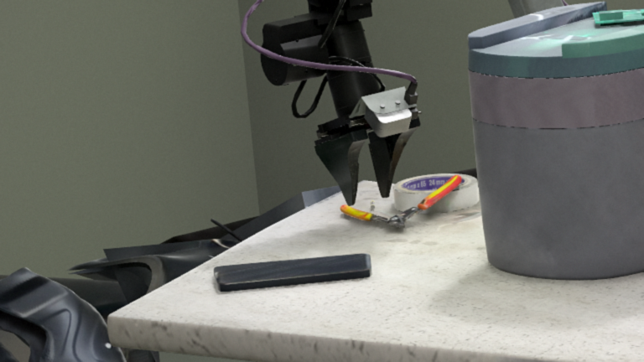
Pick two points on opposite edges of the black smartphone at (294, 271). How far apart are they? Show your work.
True span ≈ 17.1 cm
Opposite edges: (214, 279), (371, 265)
Span in the image = sqrt((371 - 214)^2 + (279 - 265)^2) = 158 px
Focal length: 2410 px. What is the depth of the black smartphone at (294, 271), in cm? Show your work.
Distance = focal length * true span / span in the image = 2410 * 17.1 / 158 = 260.8 cm
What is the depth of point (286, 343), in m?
2.44
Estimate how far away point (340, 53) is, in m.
2.81
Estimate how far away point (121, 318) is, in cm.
255.7
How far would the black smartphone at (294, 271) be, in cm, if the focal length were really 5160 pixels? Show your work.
Distance = focal length * true span / span in the image = 5160 * 17.1 / 158 = 558.5 cm
